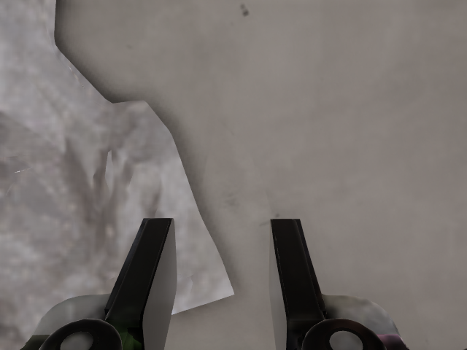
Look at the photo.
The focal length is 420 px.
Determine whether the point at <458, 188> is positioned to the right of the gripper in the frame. yes
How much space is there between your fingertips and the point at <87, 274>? 7.2cm
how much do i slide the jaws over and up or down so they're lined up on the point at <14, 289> left: 7.9cm, down: 4.1cm
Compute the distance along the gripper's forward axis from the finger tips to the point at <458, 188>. 4.6cm
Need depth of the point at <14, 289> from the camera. 15.7cm
